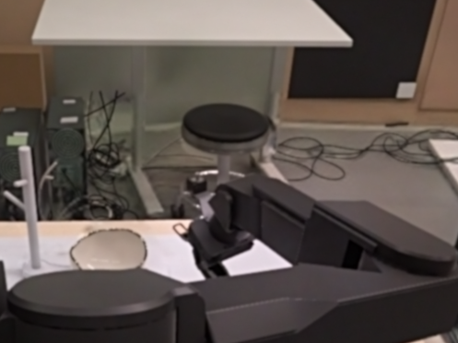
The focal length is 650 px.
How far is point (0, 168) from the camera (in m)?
2.38
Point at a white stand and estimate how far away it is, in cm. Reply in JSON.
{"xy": [31, 265], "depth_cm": 124.4}
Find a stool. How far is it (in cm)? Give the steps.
Pixel: (225, 131)
Endpoints: (196, 149), (269, 124)
Size in pixels = sqrt((269 - 196)^2 + (149 - 124)^2) = 77 px
True size: about 28.7 cm
Depth = focal length * true size / size in pixels = 650 * 28.7 / 77 = 242.3 cm
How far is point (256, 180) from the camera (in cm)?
88.5
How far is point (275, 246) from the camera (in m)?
0.84
